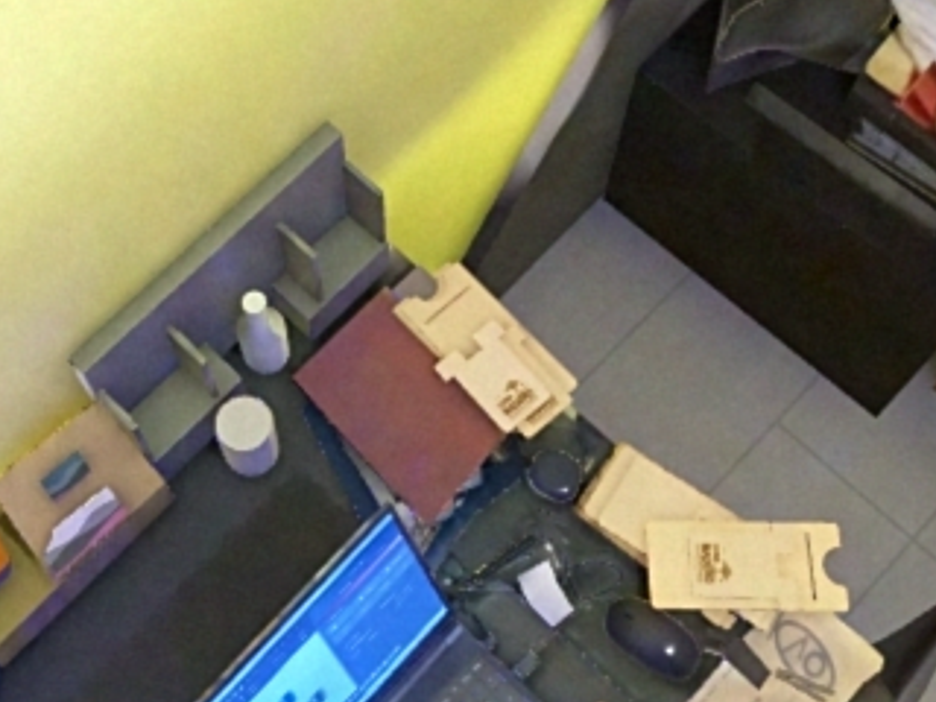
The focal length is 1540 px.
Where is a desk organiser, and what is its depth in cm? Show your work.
Pixel: (317, 200)
Edge pixels: (116, 421), (374, 184)
Span in pixels = √((374 − 116)² + (421 − 184)²) = 350 px
True span ≈ 37.0 cm
Depth = focal length × true span ÷ span in pixels = 1540 × 37.0 ÷ 350 = 162.8 cm
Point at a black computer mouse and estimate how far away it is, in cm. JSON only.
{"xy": [630, 627], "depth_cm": 158.1}
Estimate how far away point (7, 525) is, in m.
1.634
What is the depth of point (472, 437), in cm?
168.4
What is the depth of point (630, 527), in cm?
161.8
